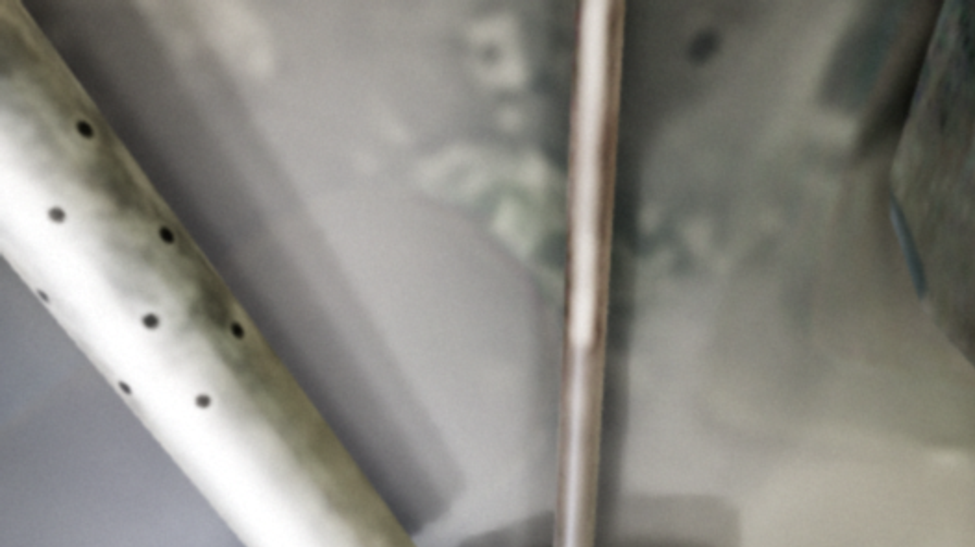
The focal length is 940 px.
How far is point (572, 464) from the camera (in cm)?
16.0
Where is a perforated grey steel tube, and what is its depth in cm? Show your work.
Pixel: (204, 359)
Edges: (97, 367), (221, 277)
Size in pixels = √((221 − 97)² + (367 − 277)²) = 153 px
Physical size ≈ 2.3 cm
Distance from the camera = focal length × physical size ÷ size in pixels = 940 × 2.3 ÷ 153 = 14.1 cm
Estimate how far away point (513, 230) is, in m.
0.157
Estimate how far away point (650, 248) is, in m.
0.158
